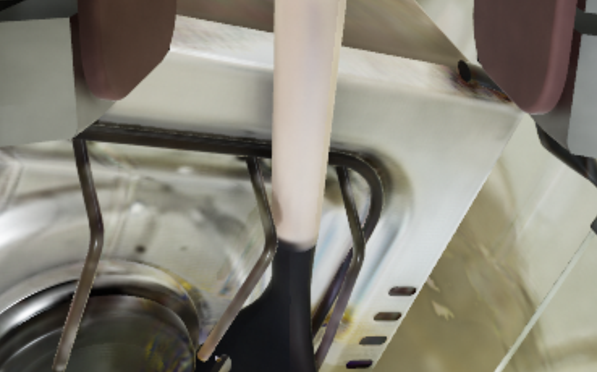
foreground pick, the black wire grate at (x=266, y=151) vs the point at (x=576, y=115): point at (x=576, y=115)
foreground pick, the point at (x=269, y=251) vs the point at (x=7, y=96): point at (x=7, y=96)
foreground pick, the point at (x=152, y=25) vs the point at (x=300, y=202): point at (x=152, y=25)
depth at the point at (x=151, y=13) (mm): 129
